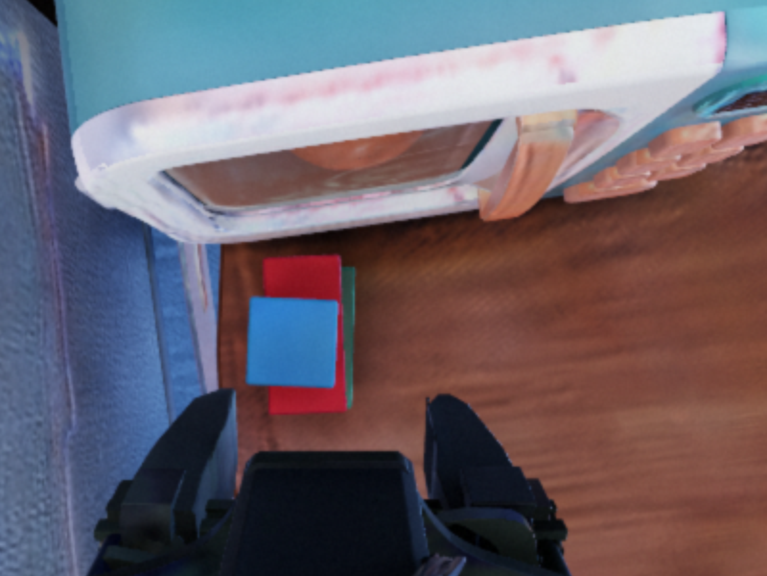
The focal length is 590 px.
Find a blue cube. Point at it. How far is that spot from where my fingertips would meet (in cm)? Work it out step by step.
Where the fingertips would meet: at (333, 427), depth ≈ 17.1 cm
Blue cube: at (280, 333), depth ≈ 19.5 cm
Ahead = object depth - fingertip depth = 19.5 - 17.1 = 2.4 cm
Right of the fingertips ≈ -1.8 cm
Down from the fingertips ≈ -2.6 cm
Distance = sqrt(ahead^2 + right^2 + down^2) = sqrt(2.4^2 + (-1.8)^2 + (-2.6)^2) = 4.0 cm
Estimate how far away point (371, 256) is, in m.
0.285
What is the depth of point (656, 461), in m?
0.283
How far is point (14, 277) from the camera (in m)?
0.356
